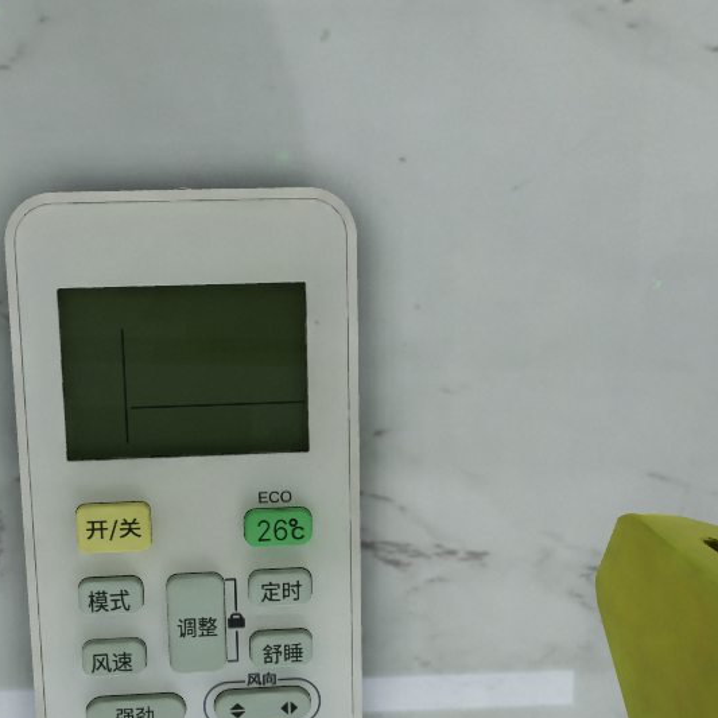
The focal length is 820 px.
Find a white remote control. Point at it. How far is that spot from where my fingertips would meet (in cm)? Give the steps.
Where the fingertips would meet: at (262, 530), depth ≈ 9.8 cm
White remote control: at (253, 573), depth ≈ 13.2 cm
Ahead = object depth − fingertip depth = 13.2 − 9.8 = 3.4 cm
Right of the fingertips ≈ -0.2 cm
Down from the fingertips ≈ 1.3 cm
Total distance = √(ahead² + right² + down²) = √(3.4² + (-0.2)² + 1.3²) = 3.6 cm
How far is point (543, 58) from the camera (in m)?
0.14
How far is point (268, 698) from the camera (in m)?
0.13
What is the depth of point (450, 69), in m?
0.14
